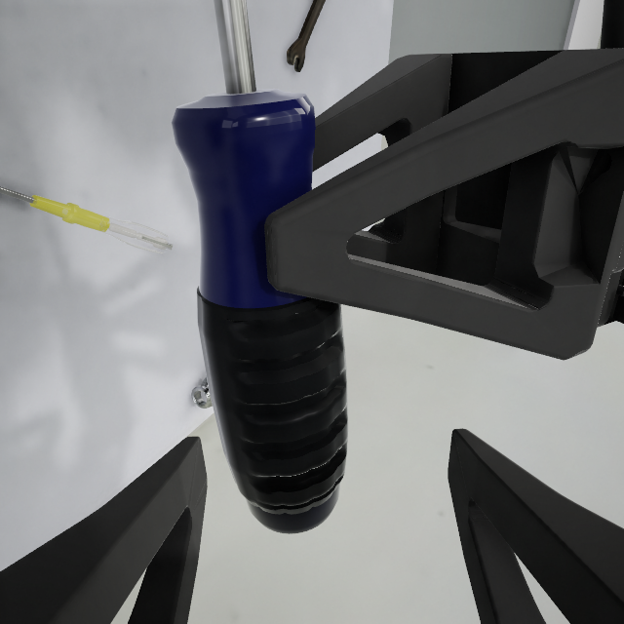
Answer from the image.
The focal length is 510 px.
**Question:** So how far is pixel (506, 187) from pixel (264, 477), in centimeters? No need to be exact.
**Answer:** I'd say 12 cm.

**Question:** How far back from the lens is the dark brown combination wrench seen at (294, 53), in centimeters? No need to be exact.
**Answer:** 44 cm from the camera.

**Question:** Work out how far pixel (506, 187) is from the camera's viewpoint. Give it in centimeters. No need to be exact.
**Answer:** It's roughly 16 cm from the lens.

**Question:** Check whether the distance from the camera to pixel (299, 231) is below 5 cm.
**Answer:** no

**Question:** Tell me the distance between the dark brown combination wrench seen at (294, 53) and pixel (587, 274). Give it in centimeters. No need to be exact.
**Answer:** Straight line: 40 cm.

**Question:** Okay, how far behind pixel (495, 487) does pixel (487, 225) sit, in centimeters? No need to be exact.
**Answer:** Just about 9 cm.

